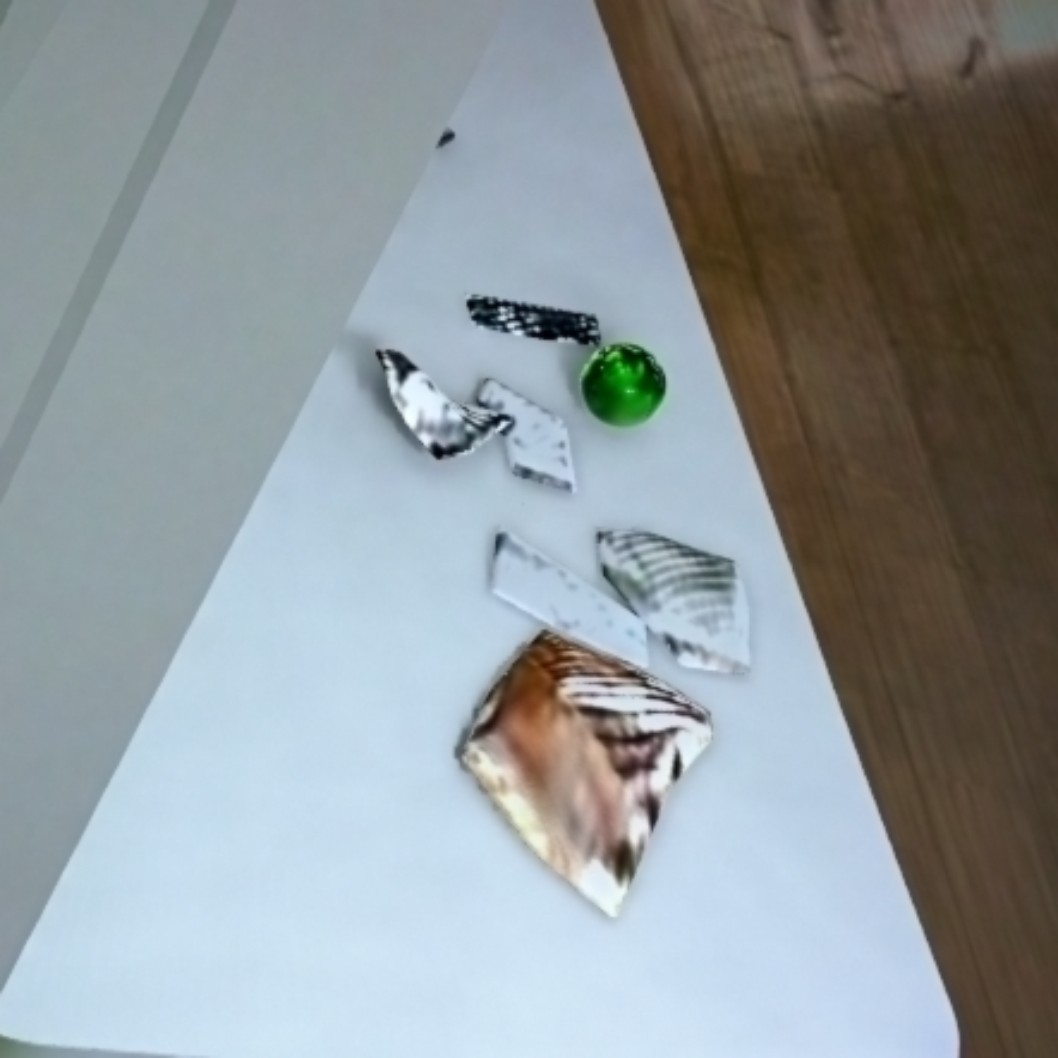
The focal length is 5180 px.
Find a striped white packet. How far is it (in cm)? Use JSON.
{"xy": [709, 592], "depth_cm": 378.3}
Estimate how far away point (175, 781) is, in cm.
346.7
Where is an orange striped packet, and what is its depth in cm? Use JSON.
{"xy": [604, 781], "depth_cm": 358.9}
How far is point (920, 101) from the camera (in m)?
5.684
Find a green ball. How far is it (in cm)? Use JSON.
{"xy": [625, 388], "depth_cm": 385.4}
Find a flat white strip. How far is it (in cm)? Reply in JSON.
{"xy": [549, 599], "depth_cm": 372.1}
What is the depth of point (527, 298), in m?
3.971
